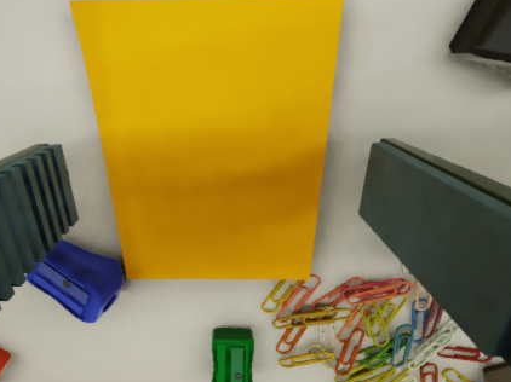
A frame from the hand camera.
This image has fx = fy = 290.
Is the blue pencil sharpener at 68,279 on the gripper's right or left side? Answer in a sentence. -> Pretty sure it's left.
which way in the cam pic up or down so the jaws face the blue pencil sharpener at 68,279
Tell me briefly. -> Looks like down.
Should the end effector go left or right so it's aligned with the spot at pixel 305,96? Answer in a sentence. -> Pretty sure it's right.
which one closer to gripper, the green pencil sharpener at 235,357 or the spot at pixel 189,185? Answer in a sentence. -> The spot at pixel 189,185 is closer.
Is the spot at pixel 497,137 right of the gripper or left of it? Tell me briefly. -> Right, that's it.
Depth of the blue pencil sharpener at 68,279 from the viewer in inches? No need to be exact. Tell me briefly. -> Roughly 4 in.
How far ahead of the fingertips is the spot at pixel 497,137, measured along the gripper's pointing direction in inches? No need to be exact. Tell me briefly. -> 1 in more.
